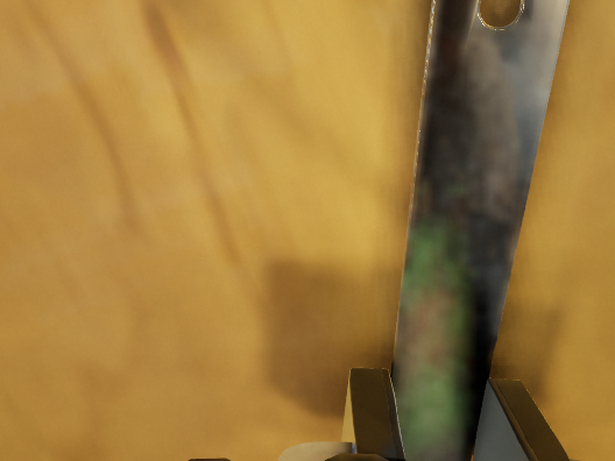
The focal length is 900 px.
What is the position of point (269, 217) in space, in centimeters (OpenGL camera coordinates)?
(-0.7, 0.2, -16.6)

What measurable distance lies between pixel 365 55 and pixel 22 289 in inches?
3.12

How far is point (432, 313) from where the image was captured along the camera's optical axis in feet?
0.525

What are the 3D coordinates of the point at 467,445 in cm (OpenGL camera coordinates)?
(3.1, -4.1, -17.1)

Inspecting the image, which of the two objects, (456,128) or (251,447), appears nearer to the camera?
(456,128)

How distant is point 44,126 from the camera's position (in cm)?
16.0

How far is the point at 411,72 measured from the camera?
15.5cm

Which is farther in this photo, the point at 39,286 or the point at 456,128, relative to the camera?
the point at 39,286

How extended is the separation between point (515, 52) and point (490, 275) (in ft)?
0.129

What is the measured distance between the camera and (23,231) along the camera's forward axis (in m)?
0.168

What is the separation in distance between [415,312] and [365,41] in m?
0.049

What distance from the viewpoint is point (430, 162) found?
0.149 meters

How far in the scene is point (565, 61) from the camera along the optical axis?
0.154 m

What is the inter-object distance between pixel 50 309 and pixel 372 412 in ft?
0.221

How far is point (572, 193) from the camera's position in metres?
0.163

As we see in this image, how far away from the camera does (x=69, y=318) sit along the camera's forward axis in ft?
0.574

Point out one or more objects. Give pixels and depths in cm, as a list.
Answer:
- metal ladle (443, 396): 16.7 cm
